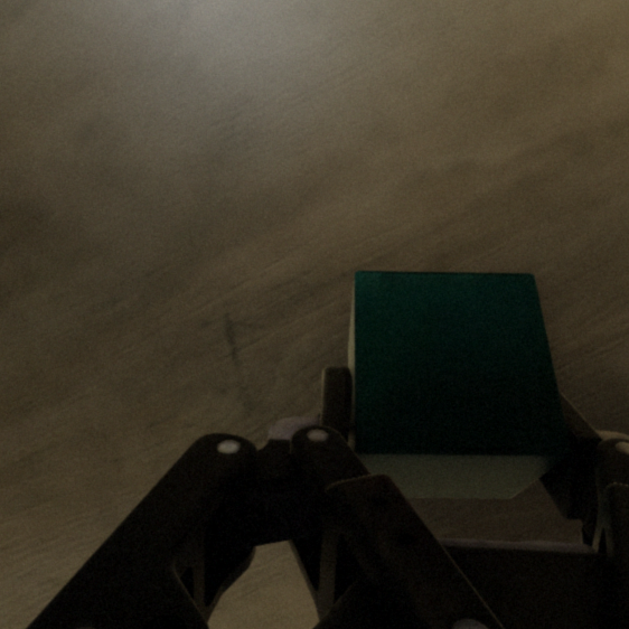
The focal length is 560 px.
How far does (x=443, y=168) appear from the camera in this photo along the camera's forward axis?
194mm

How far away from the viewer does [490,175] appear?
0.194 metres

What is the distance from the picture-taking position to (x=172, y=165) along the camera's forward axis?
0.651ft

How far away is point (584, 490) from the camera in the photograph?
12.8cm

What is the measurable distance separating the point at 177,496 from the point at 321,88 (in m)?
0.140

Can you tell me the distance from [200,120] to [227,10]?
0.036 metres

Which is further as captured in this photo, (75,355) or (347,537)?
(75,355)

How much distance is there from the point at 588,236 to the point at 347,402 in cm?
12.0

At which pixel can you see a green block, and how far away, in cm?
[482,386], 13.6 cm

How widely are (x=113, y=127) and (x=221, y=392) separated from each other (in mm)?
107

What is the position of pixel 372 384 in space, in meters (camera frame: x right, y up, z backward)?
(0.014, -0.017, -0.137)

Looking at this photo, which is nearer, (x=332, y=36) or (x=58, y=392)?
(x=332, y=36)

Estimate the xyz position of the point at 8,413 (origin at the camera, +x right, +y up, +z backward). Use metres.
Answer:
(-0.124, -0.040, -0.238)

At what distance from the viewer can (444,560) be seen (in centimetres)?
8.2

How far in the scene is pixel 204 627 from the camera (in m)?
0.077

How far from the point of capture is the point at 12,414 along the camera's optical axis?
0.238m

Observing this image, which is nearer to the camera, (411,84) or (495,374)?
(495,374)

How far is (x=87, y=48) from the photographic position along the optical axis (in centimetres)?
18.6
